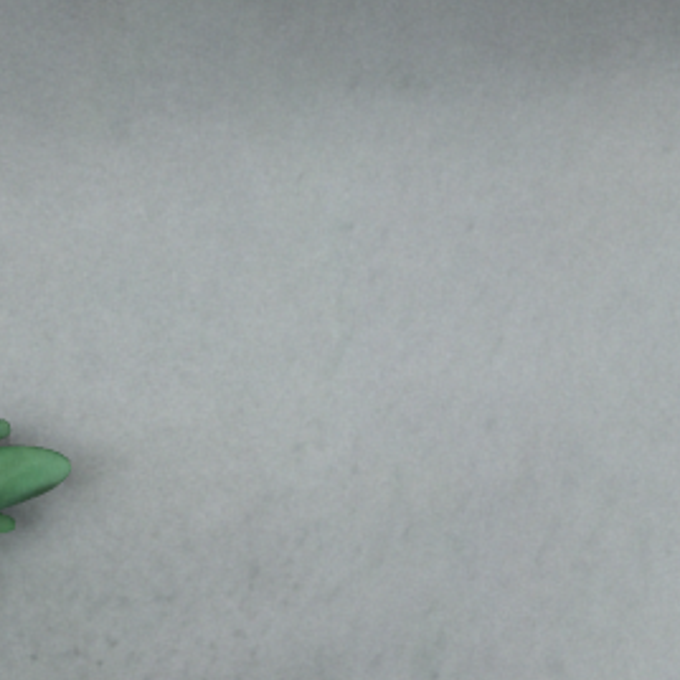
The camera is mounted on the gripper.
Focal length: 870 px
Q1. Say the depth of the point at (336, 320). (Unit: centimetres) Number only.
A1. 29.2

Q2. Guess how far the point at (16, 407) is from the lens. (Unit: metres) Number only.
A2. 0.267

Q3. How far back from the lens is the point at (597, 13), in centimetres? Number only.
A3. 35.4

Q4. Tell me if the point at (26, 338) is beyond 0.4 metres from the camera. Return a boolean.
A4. False

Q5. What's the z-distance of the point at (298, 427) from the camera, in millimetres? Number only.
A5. 275

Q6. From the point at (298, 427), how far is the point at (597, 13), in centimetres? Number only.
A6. 19.1

